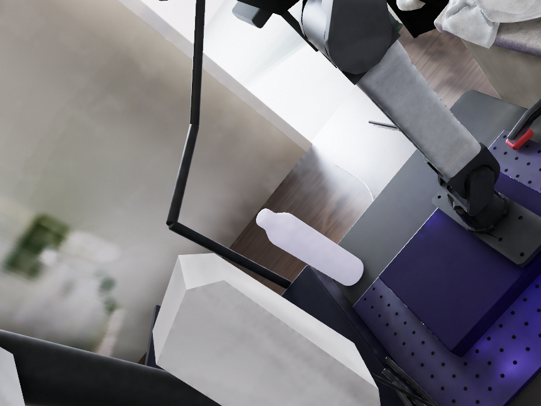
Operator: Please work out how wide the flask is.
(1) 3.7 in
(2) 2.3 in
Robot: (2) 2.3 in
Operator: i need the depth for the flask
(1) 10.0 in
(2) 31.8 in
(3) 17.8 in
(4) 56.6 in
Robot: (2) 31.8 in
